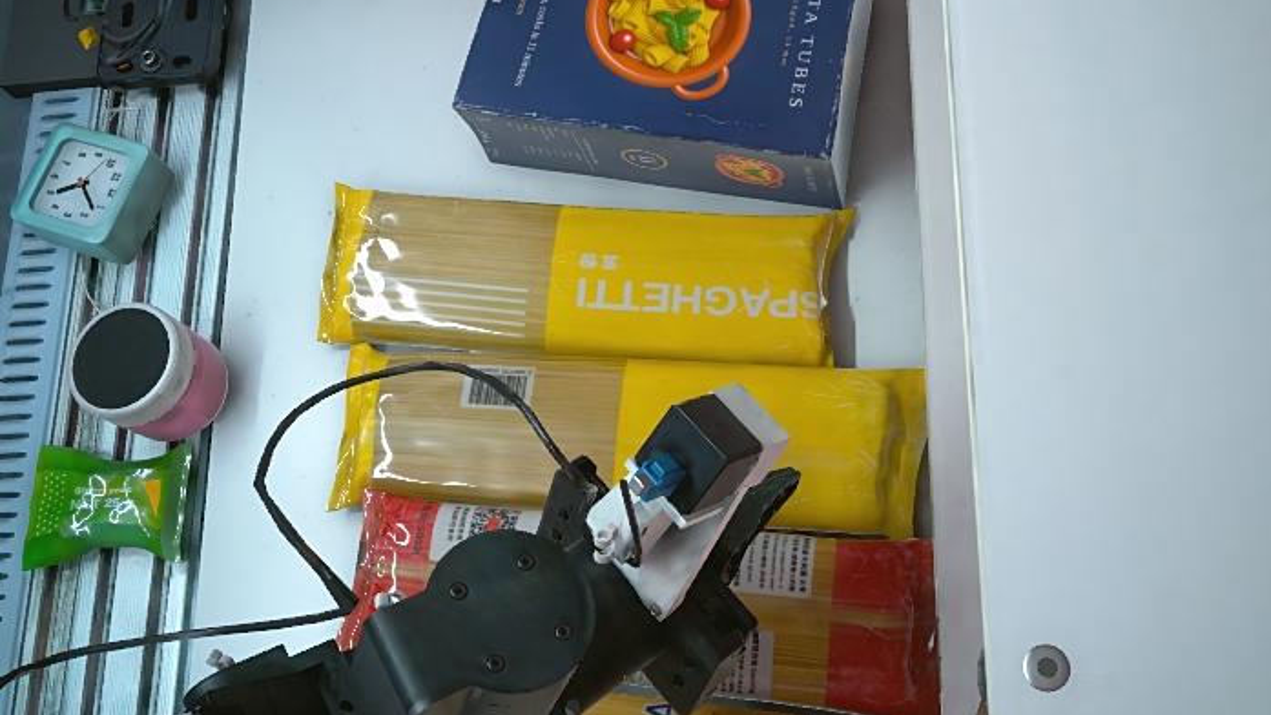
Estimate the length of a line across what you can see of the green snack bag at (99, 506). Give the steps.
True size ≈ 8.5 cm
Edge pixels: (29, 508), (183, 504)
Size in the image = √((183 - 29)² + (508 - 504)²) = 154 px
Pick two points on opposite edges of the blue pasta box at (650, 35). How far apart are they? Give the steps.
True size ≈ 20.4 cm
Edge pixels: (481, 13), (862, 64)
Size in the image = √((862 - 481)² + (64 - 13)²) = 384 px
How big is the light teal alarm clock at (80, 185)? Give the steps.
True size ≈ 7.1 cm
Edge pixels: (34, 162), (153, 222)
Size in the image = √((153 - 34)² + (222 - 162)²) = 133 px
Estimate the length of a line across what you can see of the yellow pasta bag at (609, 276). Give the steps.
True size ≈ 26.7 cm
Edge pixels: (326, 263), (827, 286)
Size in the image = √((827 - 326)² + (286 - 263)²) = 502 px
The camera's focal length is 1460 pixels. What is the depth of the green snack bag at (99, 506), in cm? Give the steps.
Depth = focal length · true size / size in the image = 1460 · 8.5 / 154 = 80.6 cm
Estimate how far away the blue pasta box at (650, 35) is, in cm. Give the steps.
Depth = focal length · true size / size in the image = 1460 · 20.4 / 384 = 77.6 cm
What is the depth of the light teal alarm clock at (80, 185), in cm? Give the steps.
Depth = focal length · true size / size in the image = 1460 · 7.1 / 133 = 77.9 cm
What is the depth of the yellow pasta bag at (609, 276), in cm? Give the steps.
Depth = focal length · true size / size in the image = 1460 · 26.7 / 502 = 77.7 cm
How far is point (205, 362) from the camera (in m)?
0.760
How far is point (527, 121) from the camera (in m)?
0.743
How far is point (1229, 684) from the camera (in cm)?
34.3
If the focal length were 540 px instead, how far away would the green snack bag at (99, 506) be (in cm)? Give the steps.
Depth = focal length · true size / size in the image = 540 · 8.5 / 154 = 29.8 cm
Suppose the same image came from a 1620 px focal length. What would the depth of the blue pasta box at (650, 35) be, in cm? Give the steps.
Depth = focal length · true size / size in the image = 1620 · 20.4 / 384 = 86.1 cm
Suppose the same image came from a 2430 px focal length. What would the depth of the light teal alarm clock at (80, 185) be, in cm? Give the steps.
Depth = focal length · true size / size in the image = 2430 · 7.1 / 133 = 129.7 cm
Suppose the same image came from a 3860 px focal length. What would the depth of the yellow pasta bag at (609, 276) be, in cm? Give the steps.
Depth = focal length · true size / size in the image = 3860 · 26.7 / 502 = 205.3 cm
